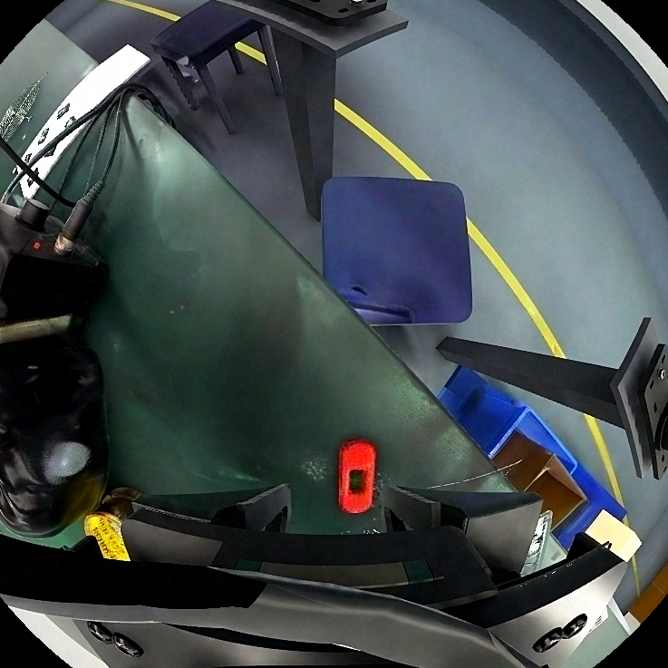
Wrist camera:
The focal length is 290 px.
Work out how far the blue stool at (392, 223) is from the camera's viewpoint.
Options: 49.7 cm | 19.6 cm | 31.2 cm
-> 49.7 cm
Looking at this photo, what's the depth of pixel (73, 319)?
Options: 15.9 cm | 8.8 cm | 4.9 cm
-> 15.9 cm
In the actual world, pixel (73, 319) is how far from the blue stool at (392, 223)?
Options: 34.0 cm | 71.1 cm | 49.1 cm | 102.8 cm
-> 49.1 cm
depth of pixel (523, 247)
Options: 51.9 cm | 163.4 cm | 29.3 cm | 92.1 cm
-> 92.1 cm
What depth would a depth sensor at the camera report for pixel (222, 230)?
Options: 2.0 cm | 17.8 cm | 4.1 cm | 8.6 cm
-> 17.8 cm
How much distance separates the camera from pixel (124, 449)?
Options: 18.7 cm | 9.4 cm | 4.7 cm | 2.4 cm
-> 18.7 cm
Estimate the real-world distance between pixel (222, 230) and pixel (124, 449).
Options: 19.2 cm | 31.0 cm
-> 19.2 cm
